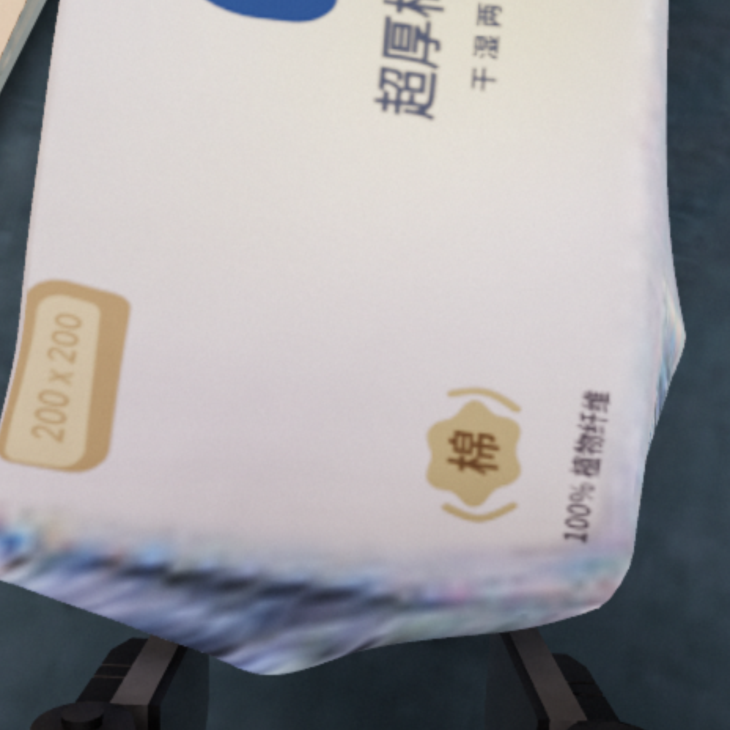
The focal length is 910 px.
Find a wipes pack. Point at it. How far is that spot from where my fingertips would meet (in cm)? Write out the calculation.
Where the fingertips would meet: at (348, 681), depth: about 15.3 cm
Wipes pack: at (412, 285), depth: about 13.3 cm
Ahead = object depth - fingertip depth = 13.3 - 15.3 = -2.0 cm
Right of the fingertips: about 1.0 cm
Down from the fingertips: about -6.2 cm
Distance = sqrt(ahead^2 + right^2 + down^2) = sqrt((-2.0)^2 + 1.0^2 + (-6.2)^2) = 6.6 cm
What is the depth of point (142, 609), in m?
0.129
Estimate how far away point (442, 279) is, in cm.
13.3
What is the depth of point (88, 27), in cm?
13.8
